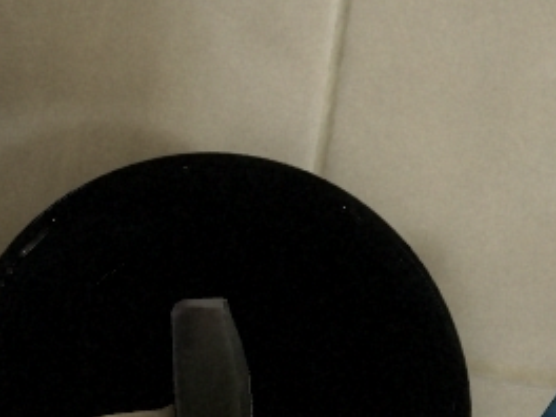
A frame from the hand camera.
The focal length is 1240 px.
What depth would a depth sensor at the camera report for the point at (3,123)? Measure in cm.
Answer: 25.1
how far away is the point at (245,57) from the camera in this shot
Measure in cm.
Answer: 25.3
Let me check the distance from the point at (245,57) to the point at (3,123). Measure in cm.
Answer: 5.1
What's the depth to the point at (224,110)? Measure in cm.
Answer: 25.2
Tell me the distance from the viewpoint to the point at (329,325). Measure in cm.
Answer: 24.4
